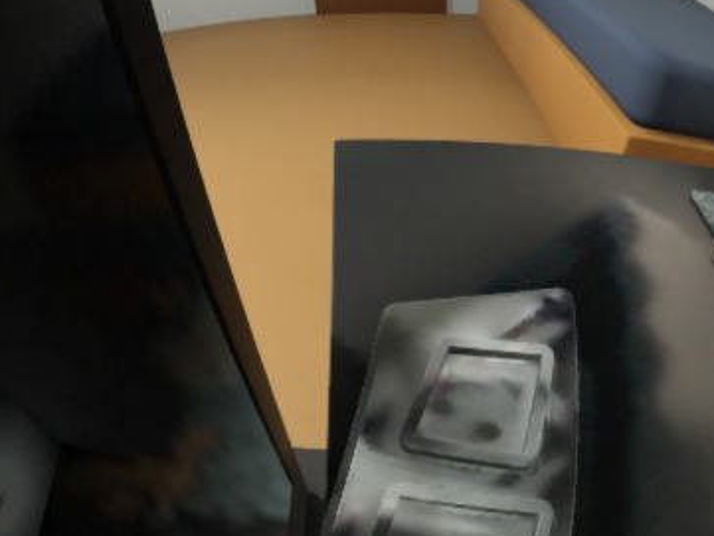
which farther the point at (165, 109) or the point at (198, 153) = point at (198, 153)
distance camera to the point at (279, 161) (cm) = 149
the point at (711, 82) range from camera (cm) = 92
the point at (497, 434) camera depth (cm) = 9
distance the point at (123, 18) to the point at (198, 153) (cm) = 161
range to the point at (123, 18) (cm) = 7
